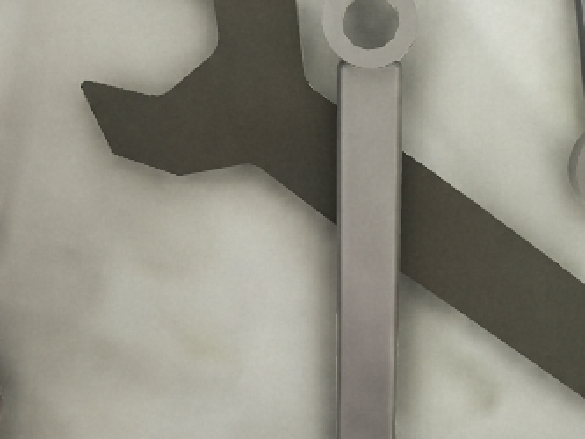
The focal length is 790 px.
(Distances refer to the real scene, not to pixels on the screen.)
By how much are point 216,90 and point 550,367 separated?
0.257ft

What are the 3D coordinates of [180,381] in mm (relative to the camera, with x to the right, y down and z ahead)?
(-21, 31, 154)

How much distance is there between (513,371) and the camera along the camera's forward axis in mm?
148

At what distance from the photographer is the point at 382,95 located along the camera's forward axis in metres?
0.133

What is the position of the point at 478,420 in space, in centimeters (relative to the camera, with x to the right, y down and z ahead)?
(3.6, 3.9, 15.0)

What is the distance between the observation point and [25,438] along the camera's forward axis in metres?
0.158

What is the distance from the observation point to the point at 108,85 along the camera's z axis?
142 mm

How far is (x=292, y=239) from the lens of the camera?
14.8 cm

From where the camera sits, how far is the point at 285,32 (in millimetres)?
138

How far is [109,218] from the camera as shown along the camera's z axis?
5.92 inches

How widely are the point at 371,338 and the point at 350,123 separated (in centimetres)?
3.8

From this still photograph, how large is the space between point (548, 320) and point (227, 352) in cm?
6.0

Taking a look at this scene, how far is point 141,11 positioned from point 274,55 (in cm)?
2.6

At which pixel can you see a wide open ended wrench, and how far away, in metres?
[524,297], 0.141 metres

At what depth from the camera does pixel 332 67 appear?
0.143 m
